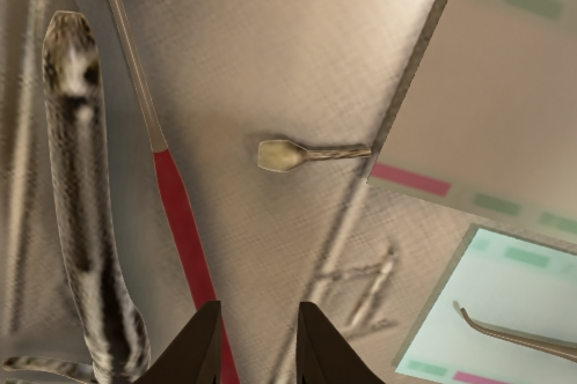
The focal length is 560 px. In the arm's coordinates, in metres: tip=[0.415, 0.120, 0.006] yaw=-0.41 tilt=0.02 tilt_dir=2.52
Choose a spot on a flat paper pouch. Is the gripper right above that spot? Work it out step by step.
Flat paper pouch: at (474, 135)
Where the gripper would land: (262, 249)
Offset right in the picture ≈ 0.044 m
Offset up in the picture ≈ 0.033 m
Picture right, in the arm's axes = (cos(yaw), sin(yaw)) = (cos(-0.41), sin(-0.41)) = (0.917, -0.399)
Picture up, in the arm's axes = (-sin(yaw), cos(yaw)) = (0.399, 0.917)
Move = offset right × picture right + offset up × picture up = 0.044 × (0.917, -0.399) + 0.033 × (0.399, 0.917) = (0.054, 0.013) m
Goal = tip + move = (0.415, 0.120) + (0.054, 0.013) = (0.469, 0.133) m
Distance to move = √(0.054² + 0.013²) = 0.056 m
Lined up (within 0.02 m)? 0.056 ≥ 0.02, so no
